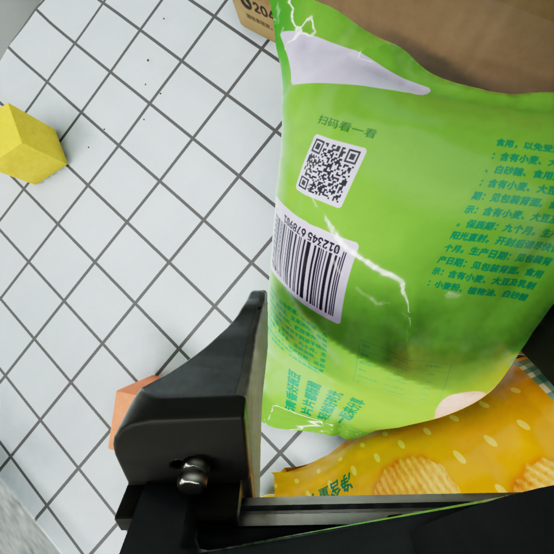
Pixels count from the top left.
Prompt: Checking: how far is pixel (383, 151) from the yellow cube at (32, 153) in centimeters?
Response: Straight line: 24.7 centimeters.

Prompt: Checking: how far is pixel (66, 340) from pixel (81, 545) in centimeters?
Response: Straight line: 14.7 centimeters.

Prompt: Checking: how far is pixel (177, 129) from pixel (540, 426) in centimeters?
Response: Straight line: 26.8 centimeters.

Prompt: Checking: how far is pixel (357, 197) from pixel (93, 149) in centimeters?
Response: Straight line: 23.6 centimeters.

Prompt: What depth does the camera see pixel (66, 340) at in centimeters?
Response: The depth is 22.5 centimeters.

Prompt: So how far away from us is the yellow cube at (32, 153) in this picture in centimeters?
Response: I'd estimate 21.2 centimeters.

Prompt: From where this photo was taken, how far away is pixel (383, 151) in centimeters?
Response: Approximately 8.6 centimeters.

